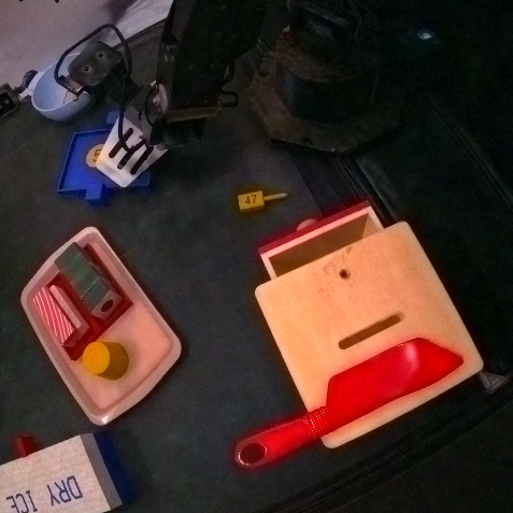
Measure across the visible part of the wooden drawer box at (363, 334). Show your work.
Real size ≈ 14.9 cm
Edge pixels: (289, 370), (448, 293)
Size in the image = √((448 − 289)² + (370 − 293)²) = 177 px
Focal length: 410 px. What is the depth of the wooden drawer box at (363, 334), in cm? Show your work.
Depth = focal length × real size / size in the image = 410 × 14.9 / 177 = 34.5 cm
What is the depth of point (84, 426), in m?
0.409
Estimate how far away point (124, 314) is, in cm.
44.8
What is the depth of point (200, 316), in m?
0.448
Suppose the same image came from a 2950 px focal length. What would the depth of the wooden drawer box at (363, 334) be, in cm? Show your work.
Depth = focal length × real size / size in the image = 2950 × 14.9 / 177 = 248.3 cm
